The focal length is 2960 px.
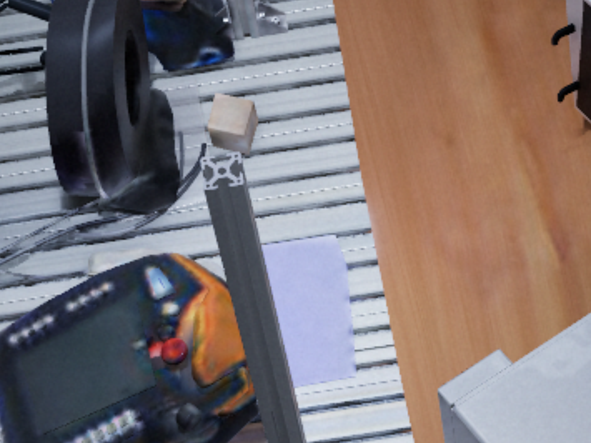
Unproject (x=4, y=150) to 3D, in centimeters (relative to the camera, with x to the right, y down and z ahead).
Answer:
(-34.3, -8.3, 349.3)

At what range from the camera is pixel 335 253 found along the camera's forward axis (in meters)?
3.349

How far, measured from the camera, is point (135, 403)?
3190 mm

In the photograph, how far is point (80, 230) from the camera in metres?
3.414

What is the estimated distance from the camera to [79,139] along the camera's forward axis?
3.312m

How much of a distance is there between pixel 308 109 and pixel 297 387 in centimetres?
38.2

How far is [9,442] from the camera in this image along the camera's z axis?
3.223 m

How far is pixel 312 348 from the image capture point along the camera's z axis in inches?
129.14

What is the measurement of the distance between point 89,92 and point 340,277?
1.147ft

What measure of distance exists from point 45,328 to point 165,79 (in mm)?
402

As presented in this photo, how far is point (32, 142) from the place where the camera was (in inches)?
137.61

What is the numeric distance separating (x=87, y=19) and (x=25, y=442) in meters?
0.473

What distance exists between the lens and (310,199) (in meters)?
3.399

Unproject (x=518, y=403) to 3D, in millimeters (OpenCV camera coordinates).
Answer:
(219, 179, 2897)

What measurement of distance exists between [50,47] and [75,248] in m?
0.250

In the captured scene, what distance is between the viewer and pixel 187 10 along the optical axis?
139.45 inches

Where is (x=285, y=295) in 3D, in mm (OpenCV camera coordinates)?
(-11, 83, 3325)
